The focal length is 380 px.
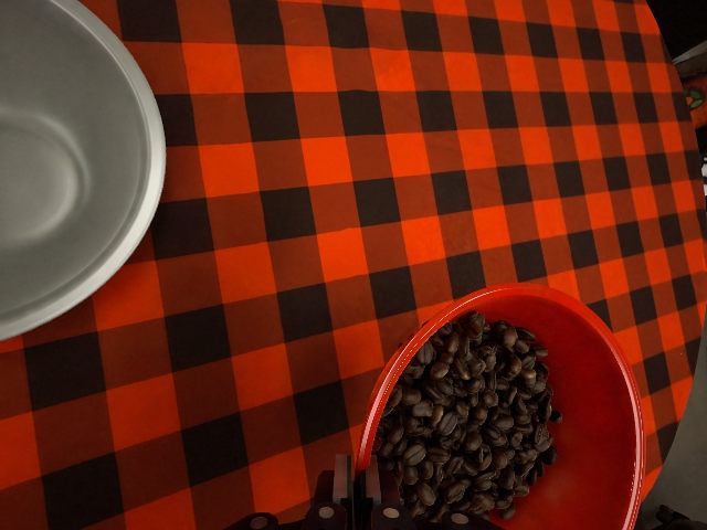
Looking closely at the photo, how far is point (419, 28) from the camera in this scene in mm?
371

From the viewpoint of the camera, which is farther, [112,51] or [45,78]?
[45,78]

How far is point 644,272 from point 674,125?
0.714ft

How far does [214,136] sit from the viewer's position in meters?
0.291

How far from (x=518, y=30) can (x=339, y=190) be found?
29.3 cm

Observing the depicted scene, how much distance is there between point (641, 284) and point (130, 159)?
0.535 metres

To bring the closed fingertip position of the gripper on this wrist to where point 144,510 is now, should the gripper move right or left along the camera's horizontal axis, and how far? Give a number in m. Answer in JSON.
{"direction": "left", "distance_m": 0.141}

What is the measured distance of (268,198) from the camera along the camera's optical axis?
0.301m

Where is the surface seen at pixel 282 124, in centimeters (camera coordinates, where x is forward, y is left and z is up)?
(31.1, 5.9, 11.6)

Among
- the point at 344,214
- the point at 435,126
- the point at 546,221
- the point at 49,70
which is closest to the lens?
the point at 49,70

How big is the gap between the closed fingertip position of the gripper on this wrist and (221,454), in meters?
0.156

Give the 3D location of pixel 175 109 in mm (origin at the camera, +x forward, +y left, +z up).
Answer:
(283, 134, 116)

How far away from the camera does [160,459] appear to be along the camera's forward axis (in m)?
0.257

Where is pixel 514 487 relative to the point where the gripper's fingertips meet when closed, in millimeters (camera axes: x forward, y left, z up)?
(53, -88, -35)

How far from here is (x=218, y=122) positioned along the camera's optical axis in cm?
29.3

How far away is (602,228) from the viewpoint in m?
0.436

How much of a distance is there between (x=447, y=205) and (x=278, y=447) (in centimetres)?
25.6

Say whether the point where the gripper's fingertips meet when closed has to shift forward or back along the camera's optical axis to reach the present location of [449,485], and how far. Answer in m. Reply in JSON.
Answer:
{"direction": "forward", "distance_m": 0.028}

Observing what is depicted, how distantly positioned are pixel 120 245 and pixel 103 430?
0.136 meters

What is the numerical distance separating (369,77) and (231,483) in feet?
1.153

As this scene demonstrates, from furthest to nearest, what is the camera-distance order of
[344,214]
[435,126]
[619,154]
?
1. [619,154]
2. [435,126]
3. [344,214]

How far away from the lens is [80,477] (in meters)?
0.241

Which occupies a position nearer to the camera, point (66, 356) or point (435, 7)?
point (66, 356)

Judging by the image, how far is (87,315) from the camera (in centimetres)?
25.1

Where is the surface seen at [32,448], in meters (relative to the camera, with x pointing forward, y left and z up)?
(0.233, 0.198, -0.114)

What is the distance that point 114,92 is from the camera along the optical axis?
22.0 cm

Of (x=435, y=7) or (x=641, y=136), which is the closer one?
(x=435, y=7)
